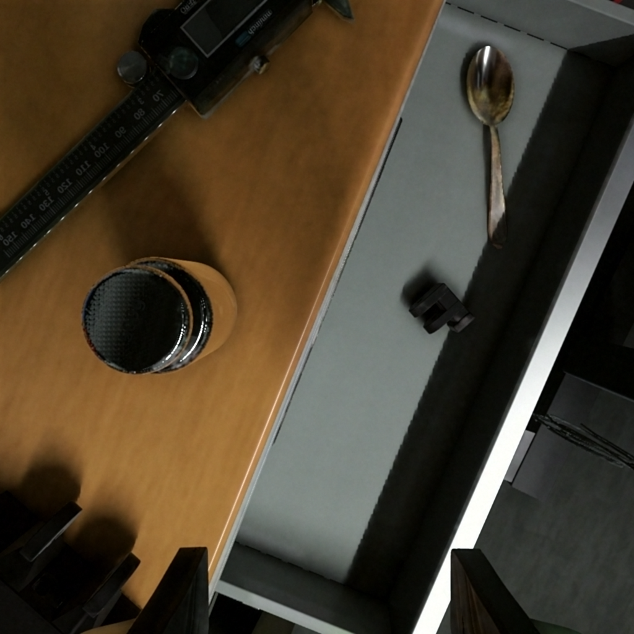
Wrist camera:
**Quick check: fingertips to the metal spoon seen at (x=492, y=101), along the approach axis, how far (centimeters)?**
Approximately 30.5 cm.

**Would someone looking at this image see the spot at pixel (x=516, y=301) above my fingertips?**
Yes.

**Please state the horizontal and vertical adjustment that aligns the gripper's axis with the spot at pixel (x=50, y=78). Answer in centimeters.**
To center the spot at pixel (x=50, y=78) on the tool axis, the gripper moves 10.7 cm to the left and 15.6 cm up.

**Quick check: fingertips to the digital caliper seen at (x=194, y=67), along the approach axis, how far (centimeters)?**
Approximately 6.3 cm.

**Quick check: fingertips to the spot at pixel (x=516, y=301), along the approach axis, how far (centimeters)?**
Approximately 31.3 cm.

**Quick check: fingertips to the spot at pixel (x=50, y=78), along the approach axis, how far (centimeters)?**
Approximately 7.9 cm.

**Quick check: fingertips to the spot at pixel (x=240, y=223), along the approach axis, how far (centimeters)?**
Approximately 7.9 cm.

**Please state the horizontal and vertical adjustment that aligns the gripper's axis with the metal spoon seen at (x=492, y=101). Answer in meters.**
Shift 0.141 m to the right and 0.234 m up.

